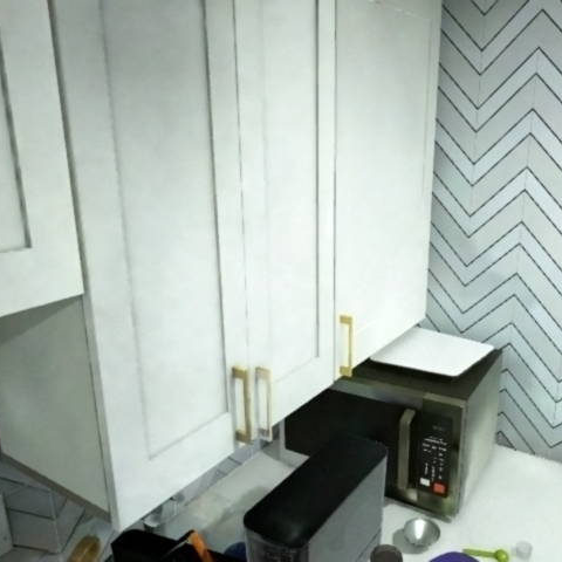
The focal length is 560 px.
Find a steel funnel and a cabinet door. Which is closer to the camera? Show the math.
Steel funnel: pixel (419, 534), depth ≈ 135.6 cm
Cabinet door: pixel (276, 309), depth ≈ 110.9 cm
Compare the depths: 110.9 < 135.6
Closer to the camera: cabinet door
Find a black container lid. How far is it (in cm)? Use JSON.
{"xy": [310, 509], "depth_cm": 107.3}
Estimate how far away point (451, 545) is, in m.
1.341
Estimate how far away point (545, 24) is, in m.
1.406
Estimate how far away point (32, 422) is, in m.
0.928
